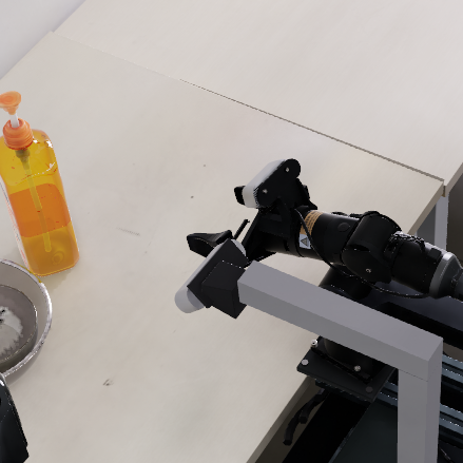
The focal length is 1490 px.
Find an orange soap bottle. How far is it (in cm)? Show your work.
Position in the image: (30, 182)
Endpoints: (3, 192), (59, 173)
Span in the image = √((59 − 3)² + (192 − 173)²) = 59 px
True span ≈ 7.6 cm
Depth = focal length × true span / span in the image = 1490 × 7.6 / 59 = 191.9 cm
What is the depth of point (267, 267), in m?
1.40
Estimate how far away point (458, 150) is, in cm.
219.7
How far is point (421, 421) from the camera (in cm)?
141.3
